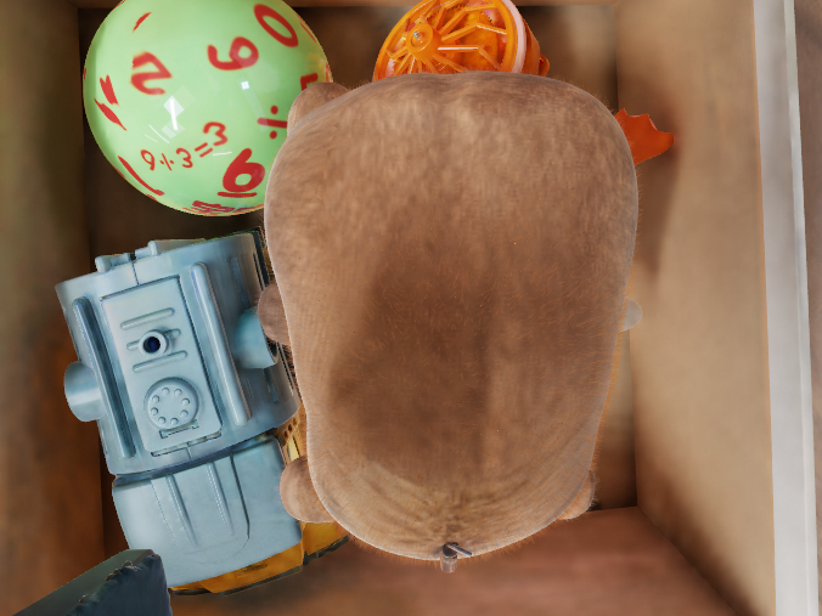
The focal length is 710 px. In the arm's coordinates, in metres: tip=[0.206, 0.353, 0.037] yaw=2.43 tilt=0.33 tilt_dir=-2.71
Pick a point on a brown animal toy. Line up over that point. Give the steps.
Brown animal toy: at (489, 195)
Where the gripper would land: (491, 492)
Gap right in the picture ≈ 0.001 m
Gap up in the picture ≈ 0.050 m
Picture right, in the arm's axes = (cos(yaw), sin(yaw)) = (cos(2.43), sin(2.43)) = (-0.757, 0.653)
Picture up, in the arm's axes = (-sin(yaw), cos(yaw)) = (-0.653, -0.757)
Move = gap right × picture right + gap up × picture up = 0.001 × (-0.757, 0.653) + 0.050 × (-0.653, -0.757) = (-0.033, -0.037) m
New position = tip + move = (0.206, 0.353) + (-0.033, -0.037) = (0.173, 0.316) m
Length of the move = √((-0.033)² + (-0.037)²) = 0.050 m
Lined up to begin with (within 0.02 m)? 0.050 ≥ 0.02, so no
